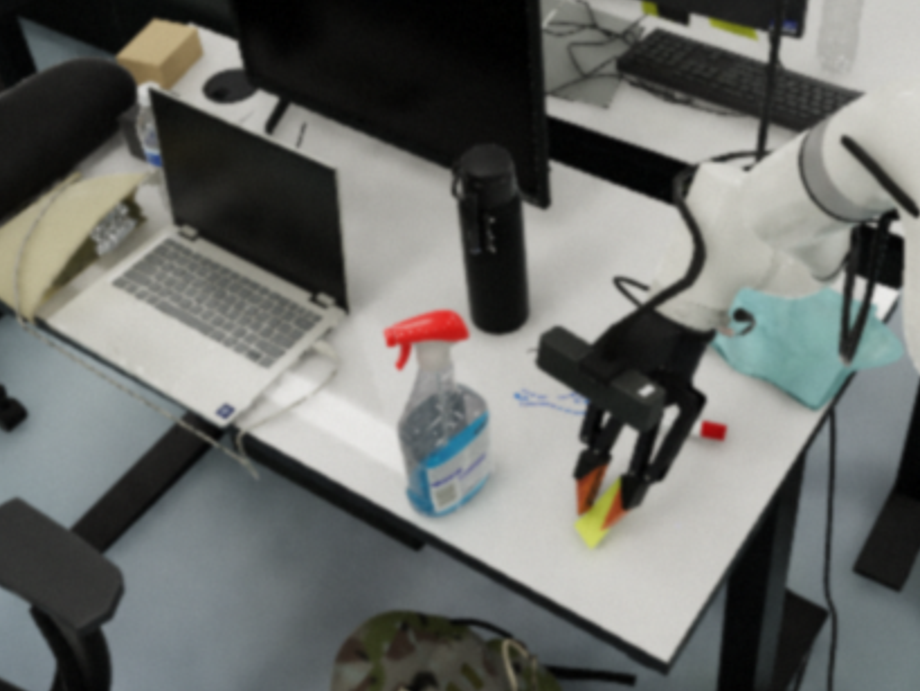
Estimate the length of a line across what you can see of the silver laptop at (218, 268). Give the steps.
True size ≈ 33.5 cm
Opposite edges: (163, 393), (275, 140)
Size in pixels = √((275 - 163)² + (393 - 140)²) = 277 px
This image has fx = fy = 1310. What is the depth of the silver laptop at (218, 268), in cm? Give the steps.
Depth = focal length × true size / size in pixels = 1310 × 33.5 / 277 = 158.4 cm
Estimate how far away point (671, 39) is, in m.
2.037
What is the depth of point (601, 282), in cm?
169.6
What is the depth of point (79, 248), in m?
1.755
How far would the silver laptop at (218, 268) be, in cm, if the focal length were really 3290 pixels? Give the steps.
Depth = focal length × true size / size in pixels = 3290 × 33.5 / 277 = 397.9 cm
